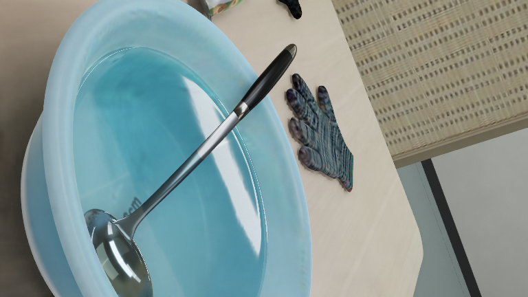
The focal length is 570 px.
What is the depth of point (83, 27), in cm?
29.8
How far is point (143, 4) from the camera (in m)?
0.352
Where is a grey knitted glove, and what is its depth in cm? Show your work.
Location: (324, 131)
Opposite edges: (294, 74), (335, 178)
Apparent size = √((335 - 294)² + (178 - 74)²) = 112 px
Actual size ≈ 14.7 cm
Depth = focal length · actual size / apparent size = 570 · 14.7 / 112 = 74.8 cm
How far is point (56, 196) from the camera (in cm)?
25.3
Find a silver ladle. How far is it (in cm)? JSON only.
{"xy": [273, 74], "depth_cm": 45.8}
